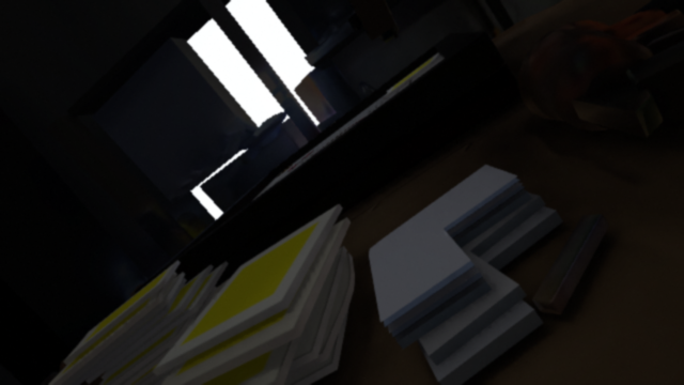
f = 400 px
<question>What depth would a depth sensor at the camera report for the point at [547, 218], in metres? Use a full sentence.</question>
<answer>From the lens, the point at [547, 218] is about 0.161 m away.</answer>
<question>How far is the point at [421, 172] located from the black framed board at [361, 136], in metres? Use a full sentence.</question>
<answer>The segment joining the point at [421, 172] and the black framed board at [361, 136] has a length of 0.065 m.</answer>
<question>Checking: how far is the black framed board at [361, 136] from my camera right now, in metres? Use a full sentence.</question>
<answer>The depth at the black framed board at [361, 136] is 0.368 m.</answer>
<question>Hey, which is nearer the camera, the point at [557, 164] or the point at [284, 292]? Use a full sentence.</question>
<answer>Of the point at [557, 164] and the point at [284, 292], the lower depth value goes to the point at [284, 292].</answer>
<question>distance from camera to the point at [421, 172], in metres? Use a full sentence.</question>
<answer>In this image, the depth of the point at [421, 172] is roughly 0.355 m.</answer>
